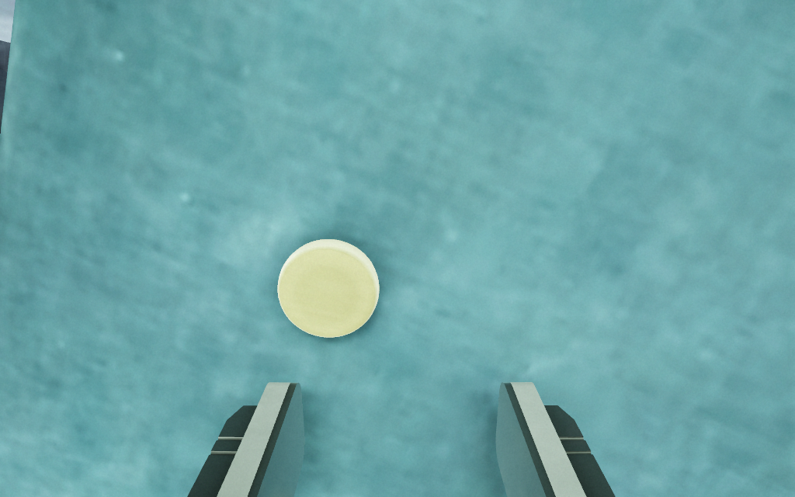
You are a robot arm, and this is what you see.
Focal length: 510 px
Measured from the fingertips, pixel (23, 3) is 5 in away.
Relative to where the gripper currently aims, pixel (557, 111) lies 2 in right and 3 in up.
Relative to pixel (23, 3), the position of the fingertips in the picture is lower.
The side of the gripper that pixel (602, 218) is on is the right.
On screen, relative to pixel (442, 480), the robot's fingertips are higher.
